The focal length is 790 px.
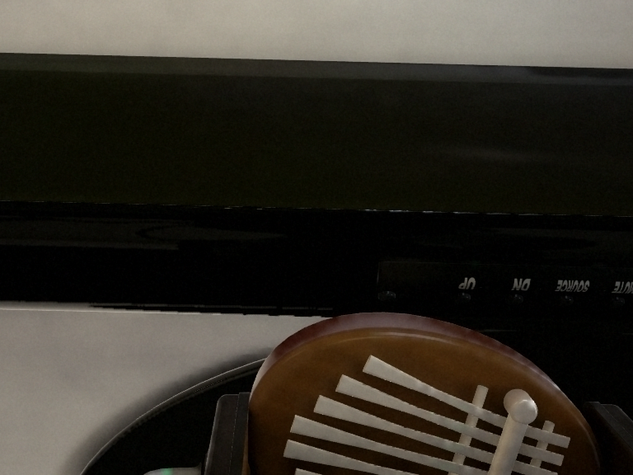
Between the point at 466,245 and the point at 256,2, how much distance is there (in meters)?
0.113

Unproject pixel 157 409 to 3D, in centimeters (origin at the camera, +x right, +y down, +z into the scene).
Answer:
(-6.0, 6.5, 29.5)

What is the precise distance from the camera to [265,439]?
151 millimetres

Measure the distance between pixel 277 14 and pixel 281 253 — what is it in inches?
3.86

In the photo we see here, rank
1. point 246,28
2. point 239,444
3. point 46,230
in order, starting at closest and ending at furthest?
point 239,444 < point 46,230 < point 246,28

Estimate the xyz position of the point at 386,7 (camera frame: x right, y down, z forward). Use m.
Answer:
(0.023, -0.075, 0.259)

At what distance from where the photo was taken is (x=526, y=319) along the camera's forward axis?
21.6 centimetres

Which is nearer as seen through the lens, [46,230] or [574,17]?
[46,230]

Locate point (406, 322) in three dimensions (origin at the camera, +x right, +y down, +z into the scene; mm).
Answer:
(18, 16, 155)

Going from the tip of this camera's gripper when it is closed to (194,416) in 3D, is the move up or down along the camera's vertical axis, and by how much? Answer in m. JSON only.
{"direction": "down", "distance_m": 0.026}

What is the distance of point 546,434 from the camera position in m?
0.147

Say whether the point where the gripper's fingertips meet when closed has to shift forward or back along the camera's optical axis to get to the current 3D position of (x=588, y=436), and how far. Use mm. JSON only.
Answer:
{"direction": "back", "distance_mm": 20}

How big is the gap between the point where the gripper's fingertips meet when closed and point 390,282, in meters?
0.040

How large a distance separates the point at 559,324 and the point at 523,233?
3.6 cm

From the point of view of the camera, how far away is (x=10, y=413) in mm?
301

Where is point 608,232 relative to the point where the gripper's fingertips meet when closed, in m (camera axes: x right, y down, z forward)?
(0.053, -0.042, 0.029)

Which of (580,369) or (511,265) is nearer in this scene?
(511,265)

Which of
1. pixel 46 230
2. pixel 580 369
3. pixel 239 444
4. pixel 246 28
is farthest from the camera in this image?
pixel 580 369

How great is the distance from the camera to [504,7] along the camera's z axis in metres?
0.260

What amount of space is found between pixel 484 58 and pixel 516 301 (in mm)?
97

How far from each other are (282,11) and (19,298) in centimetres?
12.4

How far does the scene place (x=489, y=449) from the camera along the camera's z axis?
0.496ft

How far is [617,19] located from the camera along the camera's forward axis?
0.262 metres

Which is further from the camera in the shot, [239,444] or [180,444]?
[180,444]

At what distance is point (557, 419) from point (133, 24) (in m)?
0.183

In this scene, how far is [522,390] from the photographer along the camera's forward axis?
0.148 meters

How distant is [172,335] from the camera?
0.293 m
